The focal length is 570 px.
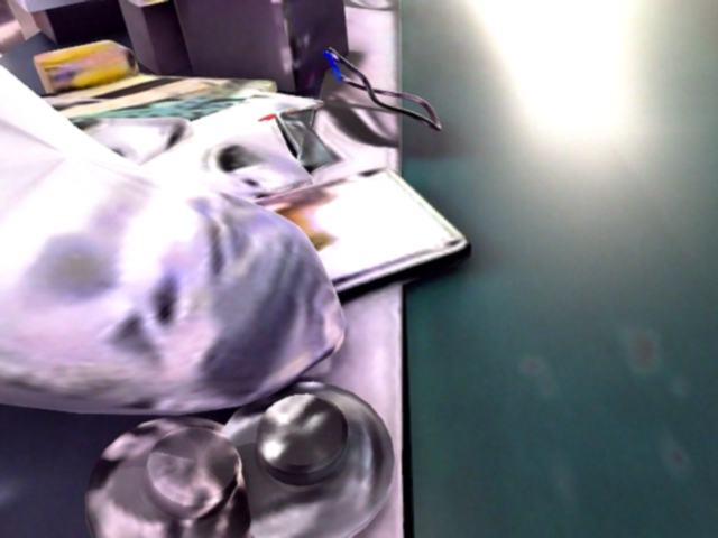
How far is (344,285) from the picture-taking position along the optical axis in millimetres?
232

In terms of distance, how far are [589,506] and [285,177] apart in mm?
207

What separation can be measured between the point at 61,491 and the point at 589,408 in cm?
17.5

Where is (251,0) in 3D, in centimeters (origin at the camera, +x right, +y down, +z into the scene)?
(-7.2, -18.1, 38.6)

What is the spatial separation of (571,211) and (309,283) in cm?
15.1

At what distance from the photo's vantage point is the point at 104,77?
0.423 metres

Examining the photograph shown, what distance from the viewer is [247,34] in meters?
0.405

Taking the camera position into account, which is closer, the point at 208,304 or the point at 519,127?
the point at 208,304

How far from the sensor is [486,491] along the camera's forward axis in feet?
0.577

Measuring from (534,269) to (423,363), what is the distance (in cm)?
7.5

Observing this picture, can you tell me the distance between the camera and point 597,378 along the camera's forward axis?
8.12 inches

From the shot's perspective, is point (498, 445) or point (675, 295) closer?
point (498, 445)

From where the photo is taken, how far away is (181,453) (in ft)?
0.500

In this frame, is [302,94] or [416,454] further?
[302,94]

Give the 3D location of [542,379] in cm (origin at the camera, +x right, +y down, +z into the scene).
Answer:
(6.6, 4.0, 20.8)

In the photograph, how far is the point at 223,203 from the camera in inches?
8.35

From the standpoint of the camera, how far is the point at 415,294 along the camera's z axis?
248 millimetres
